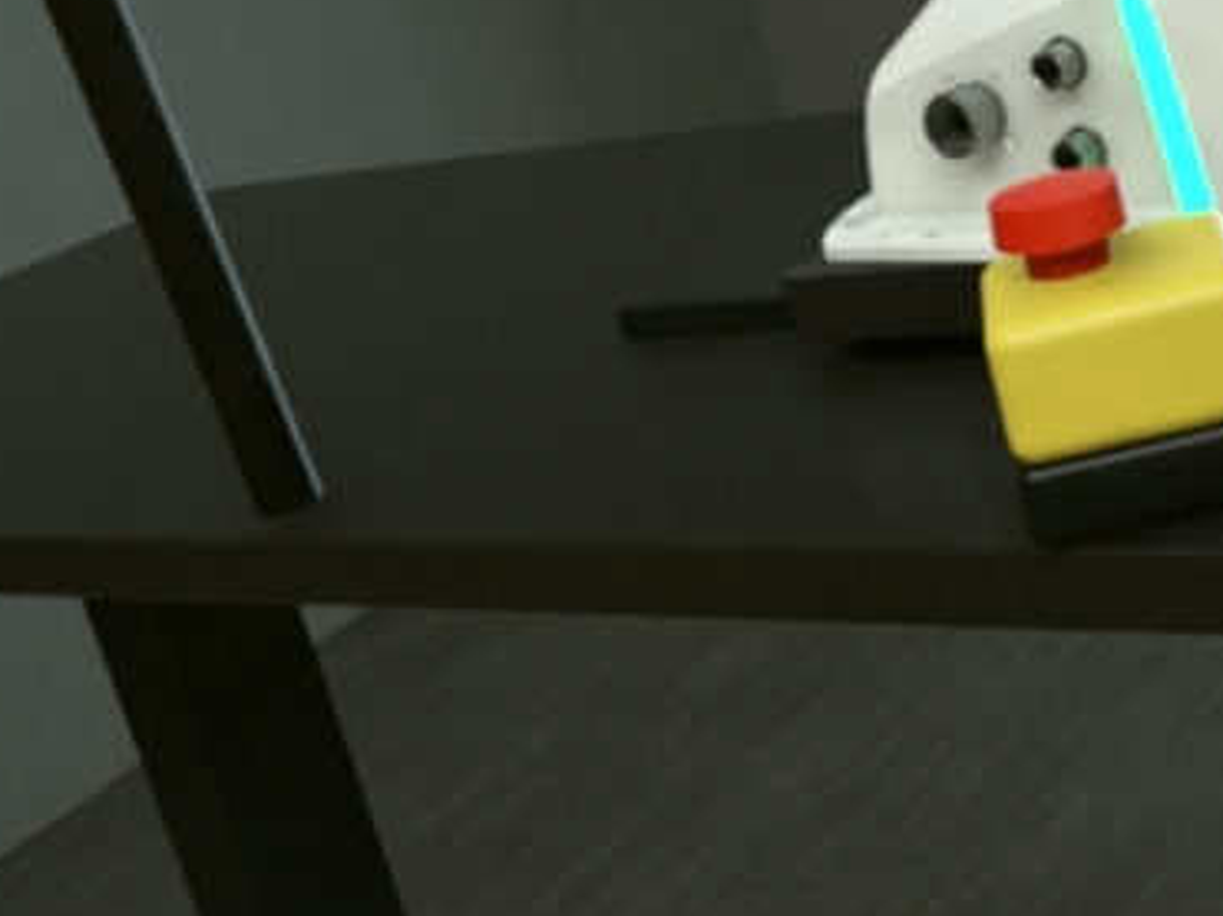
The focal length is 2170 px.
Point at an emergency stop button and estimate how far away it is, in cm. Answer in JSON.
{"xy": [1148, 362], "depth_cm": 55.2}
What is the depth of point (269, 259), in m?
1.212
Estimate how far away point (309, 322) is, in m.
1.036
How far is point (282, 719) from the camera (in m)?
1.242
